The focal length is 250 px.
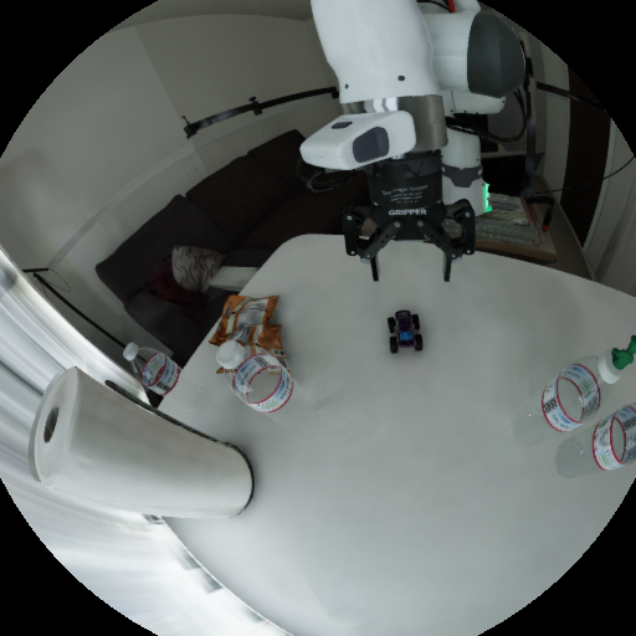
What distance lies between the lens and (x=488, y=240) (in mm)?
535

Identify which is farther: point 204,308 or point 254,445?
point 204,308

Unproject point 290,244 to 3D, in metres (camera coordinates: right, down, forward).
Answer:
(-0.083, -0.219, 0.700)

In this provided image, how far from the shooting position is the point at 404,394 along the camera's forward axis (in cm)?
33.7

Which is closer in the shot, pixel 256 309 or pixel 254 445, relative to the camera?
pixel 254 445

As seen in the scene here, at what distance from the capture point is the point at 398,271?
0.50m

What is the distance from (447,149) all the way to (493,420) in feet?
1.94

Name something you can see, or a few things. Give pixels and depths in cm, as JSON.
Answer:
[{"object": "toy car", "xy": [404, 326], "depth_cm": 35.6}, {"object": "paper towel holder", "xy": [139, 401], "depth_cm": 22.4}, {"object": "water bottle", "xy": [265, 380], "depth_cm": 24.1}, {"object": "white paper towel roll", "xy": [80, 446], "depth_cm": 10.1}]

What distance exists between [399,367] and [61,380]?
0.45m

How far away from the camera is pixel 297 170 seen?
30.1 cm

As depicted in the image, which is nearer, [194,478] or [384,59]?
[384,59]

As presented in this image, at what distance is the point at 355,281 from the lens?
0.52 meters

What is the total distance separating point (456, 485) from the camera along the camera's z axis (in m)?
0.23

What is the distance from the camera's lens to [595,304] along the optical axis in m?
0.27

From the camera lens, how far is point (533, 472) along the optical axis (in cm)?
19.1

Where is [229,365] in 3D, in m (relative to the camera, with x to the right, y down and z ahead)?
(-0.084, 0.045, 0.220)

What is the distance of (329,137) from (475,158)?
1.770 feet

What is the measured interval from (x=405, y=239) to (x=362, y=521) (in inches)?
13.90
